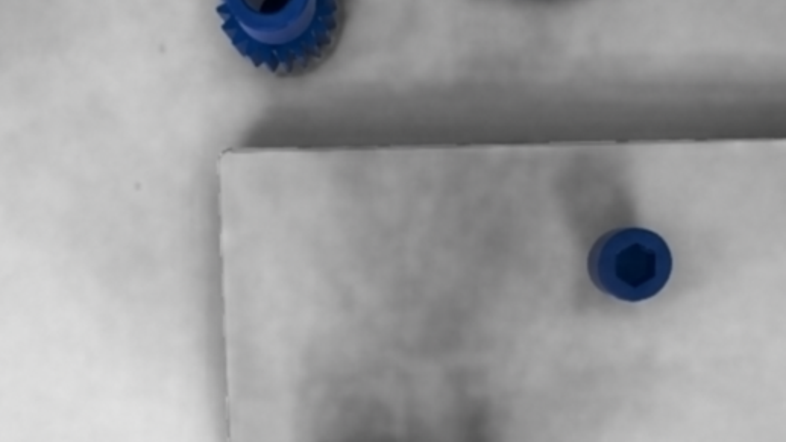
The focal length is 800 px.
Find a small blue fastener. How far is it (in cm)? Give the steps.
Pixel: (642, 263)
Edges: (587, 265), (671, 265)
Apparent size = 671 - 587 = 84 px
Actual size ≈ 1.4 cm
Depth = focal length · actual size / apparent size = 800 · 1.4 / 84 = 13.3 cm
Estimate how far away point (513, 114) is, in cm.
16.3
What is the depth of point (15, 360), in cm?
17.5
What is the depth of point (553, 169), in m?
0.151
